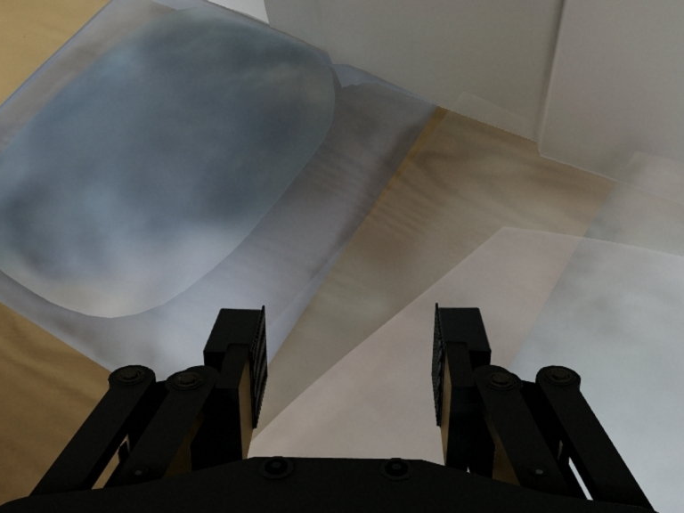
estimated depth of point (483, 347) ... 150 mm
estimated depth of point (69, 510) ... 109 mm
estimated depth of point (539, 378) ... 141 mm
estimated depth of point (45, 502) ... 110 mm
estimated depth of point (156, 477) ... 121 mm
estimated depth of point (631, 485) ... 116 mm
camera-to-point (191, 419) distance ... 133 mm
